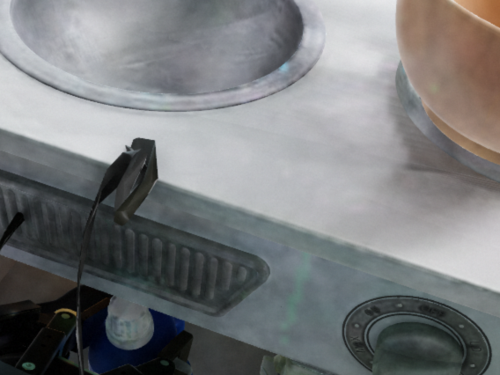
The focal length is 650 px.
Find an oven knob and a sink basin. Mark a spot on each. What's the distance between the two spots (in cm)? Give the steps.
Oven knob: at (407, 364), depth ≈ 25.4 cm
Sink basin: at (115, 46), depth ≈ 37.7 cm
Gap in the image plane ≈ 21.1 cm
Depth gap = 37.7 - 25.4 = 12.3 cm
Straight-line distance = sqrt(gap in the image plane^2 + depth gap^2) = sqrt(21.1^2 + 12.3^2) = 24.4 cm
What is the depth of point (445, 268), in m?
0.228
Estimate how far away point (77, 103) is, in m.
0.266
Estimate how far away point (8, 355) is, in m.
0.335
